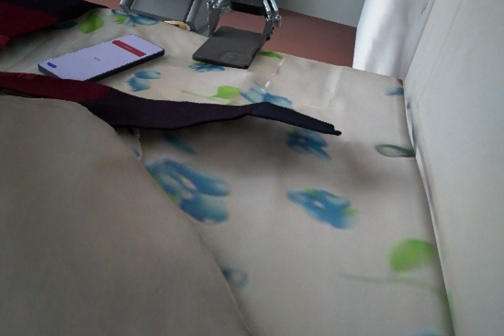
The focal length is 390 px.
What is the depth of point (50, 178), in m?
0.254
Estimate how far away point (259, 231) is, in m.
0.330
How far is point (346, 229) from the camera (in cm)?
35.3
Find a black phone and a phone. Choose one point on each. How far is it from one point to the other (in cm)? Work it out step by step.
Black phone: pixel (218, 45), depth ≈ 64.0 cm
Phone: pixel (72, 64), depth ≈ 52.6 cm
Offset across the image ≈ 18.0 cm
Depth offset = 64.0 - 52.6 = 11.4 cm
Straight-line distance = √(offset across the image² + depth offset²) = √(18.0² + 11.4²) = 21.3 cm
